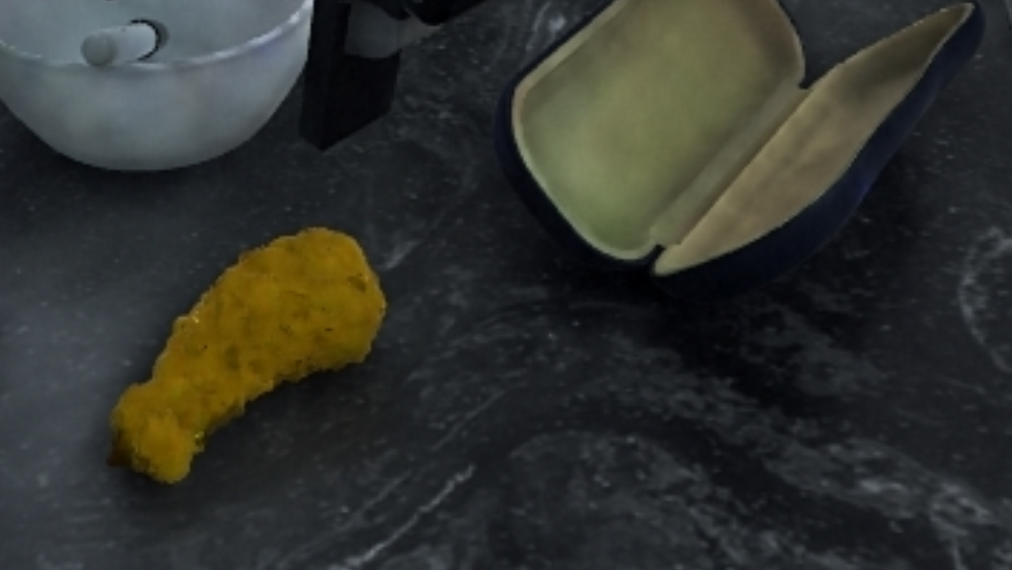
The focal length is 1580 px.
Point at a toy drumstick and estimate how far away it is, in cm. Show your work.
Position in the image: (320, 323)
Edge pixels: (109, 432), (367, 264)
Apparent span = √((367 - 109)² + (432 - 264)²) = 308 px
Physical span ≈ 8.0 cm
Depth = focal length · physical span / apparent span = 1580 · 8.0 / 308 = 41.0 cm
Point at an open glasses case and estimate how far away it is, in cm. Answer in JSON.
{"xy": [700, 38], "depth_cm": 52.8}
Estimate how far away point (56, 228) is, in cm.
47.8
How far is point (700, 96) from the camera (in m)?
0.515
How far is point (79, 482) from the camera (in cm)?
38.9
